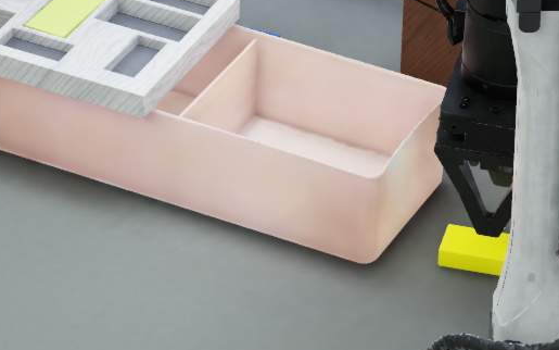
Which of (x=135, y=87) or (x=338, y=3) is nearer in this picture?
(x=135, y=87)

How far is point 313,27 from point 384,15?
0.171 ft

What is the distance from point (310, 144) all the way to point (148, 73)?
13.8 cm

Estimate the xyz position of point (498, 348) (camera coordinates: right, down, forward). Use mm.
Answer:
(112, 88, 1788)

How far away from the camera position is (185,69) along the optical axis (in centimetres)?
220.6

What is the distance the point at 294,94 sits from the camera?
89.06 inches

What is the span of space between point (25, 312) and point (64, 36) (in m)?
0.20

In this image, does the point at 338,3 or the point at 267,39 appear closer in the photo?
the point at 267,39

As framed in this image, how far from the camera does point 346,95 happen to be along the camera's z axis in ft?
7.36

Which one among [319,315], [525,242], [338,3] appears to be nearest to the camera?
[525,242]

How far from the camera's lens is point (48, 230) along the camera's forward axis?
2.19m

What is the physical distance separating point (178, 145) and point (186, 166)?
15mm

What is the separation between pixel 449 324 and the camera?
2.11 meters

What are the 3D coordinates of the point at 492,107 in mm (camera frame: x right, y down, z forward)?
(125, -40, 2062)

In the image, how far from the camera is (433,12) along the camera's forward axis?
2.26 meters

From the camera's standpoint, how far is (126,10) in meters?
2.26

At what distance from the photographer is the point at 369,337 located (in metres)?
2.10
